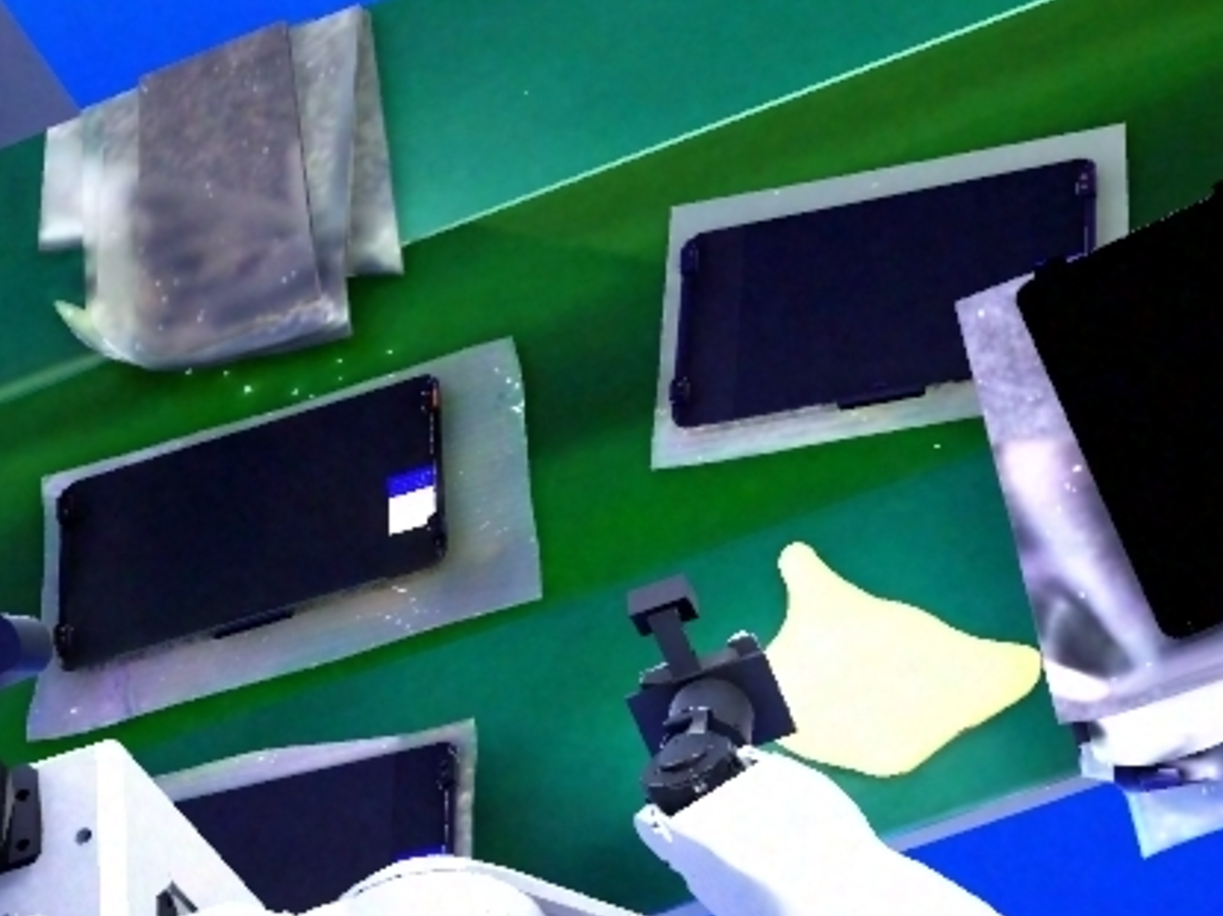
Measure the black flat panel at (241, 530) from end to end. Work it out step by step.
Physical size ≈ 33.7 cm
Edges: (59, 586), (441, 469)
Apparent size = √((441 − 59)² + (586 − 469)²) = 400 px
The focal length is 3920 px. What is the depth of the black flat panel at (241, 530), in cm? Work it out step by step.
Depth = focal length × physical size ÷ apparent size = 3920 × 33.7 ÷ 400 = 330.3 cm
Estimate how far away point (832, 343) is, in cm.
303.2
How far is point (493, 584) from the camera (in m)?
3.037
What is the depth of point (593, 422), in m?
3.095
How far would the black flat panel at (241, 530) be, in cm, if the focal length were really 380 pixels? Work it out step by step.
Depth = focal length × physical size ÷ apparent size = 380 × 33.7 ÷ 400 = 32.0 cm
